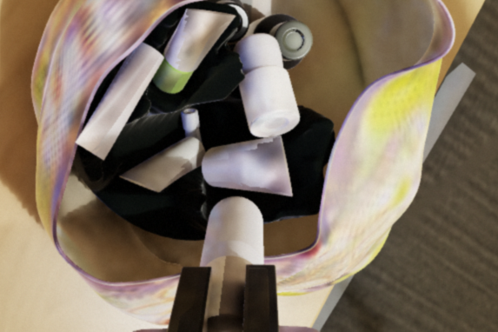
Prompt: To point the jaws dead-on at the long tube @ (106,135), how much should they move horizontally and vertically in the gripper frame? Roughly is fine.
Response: Left 5 centimeters, up 3 centimeters

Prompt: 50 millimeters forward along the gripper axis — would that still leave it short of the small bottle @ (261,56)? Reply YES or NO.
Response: YES

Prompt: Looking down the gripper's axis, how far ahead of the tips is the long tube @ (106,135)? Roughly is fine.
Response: 6 centimeters

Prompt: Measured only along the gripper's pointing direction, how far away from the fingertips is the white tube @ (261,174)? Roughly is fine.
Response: 9 centimeters

